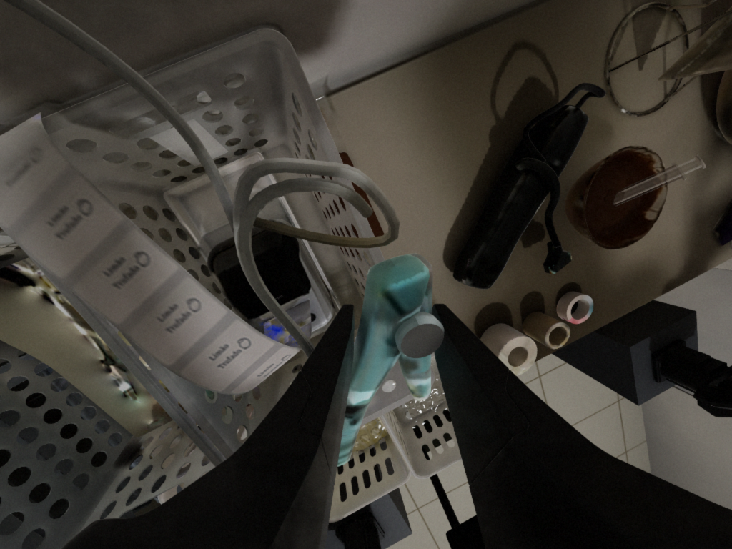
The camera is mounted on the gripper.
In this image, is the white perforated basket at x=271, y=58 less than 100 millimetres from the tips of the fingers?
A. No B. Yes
A
